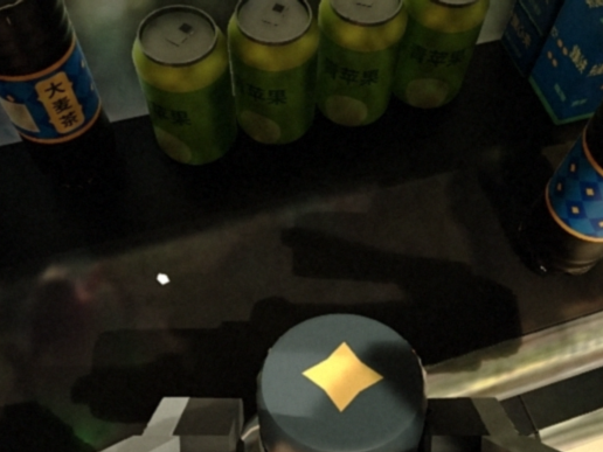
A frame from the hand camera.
Q1. left/right distance from the fingertips to the green can at pixel <257, 46>
[cm] No need to be exact.
A1. I'd say 5 centimetres left.

Q2. Along the gripper's pointing direction, would the spot at pixel <177, 88> lie beyond a 60 centimetres advance?
A2. no

Q3. Does aligning the hand with the dark bottle at pixel <595, 200> involve moving right?
A3. yes

Q4. in gripper frame, up/down to the green can at pixel <257, 46> in cm? No need to be exact.
A4. 10 centimetres up in the tool frame.

Q5. What left/right and up/down correction puts the spot at pixel <455, 1> dead ahead of the jaws in cm? No need to be exact.
A5. 9 centimetres right and 14 centimetres up.

Q6. Should the jaws be shifted right to match up with the spot at pixel <560, 318>?
A6. yes

Q7. How far should you strafe to line up with the spot at pixel <177, 88> in cm? No need to be exact.
A7. That's 10 centimetres left.

Q8. How far forward of the tool tip is the green can at pixel <257, 46>, along the tool axis in cm? No need to be exact.
A8. 34 centimetres forward.

